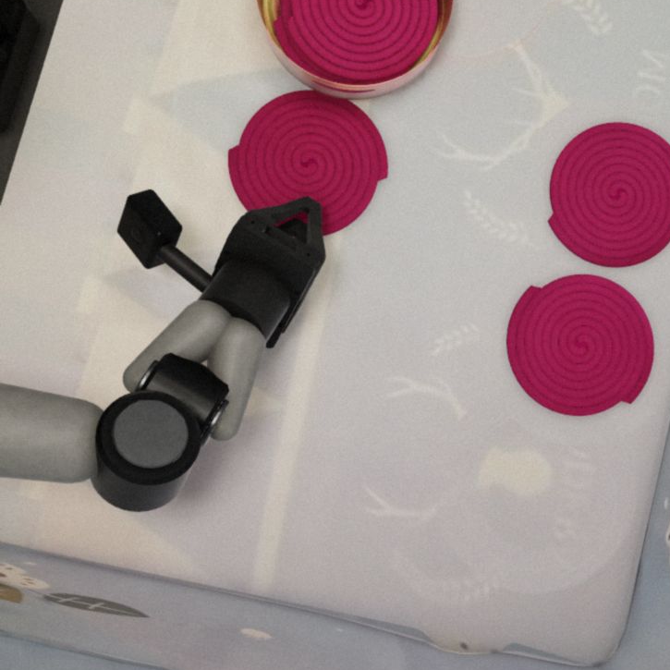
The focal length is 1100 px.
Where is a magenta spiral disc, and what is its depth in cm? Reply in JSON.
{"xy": [598, 171], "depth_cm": 94.7}
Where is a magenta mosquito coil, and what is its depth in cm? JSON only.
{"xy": [335, 175], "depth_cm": 91.5}
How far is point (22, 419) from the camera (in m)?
0.66
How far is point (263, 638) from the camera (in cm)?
77.3
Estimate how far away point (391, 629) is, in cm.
91.4
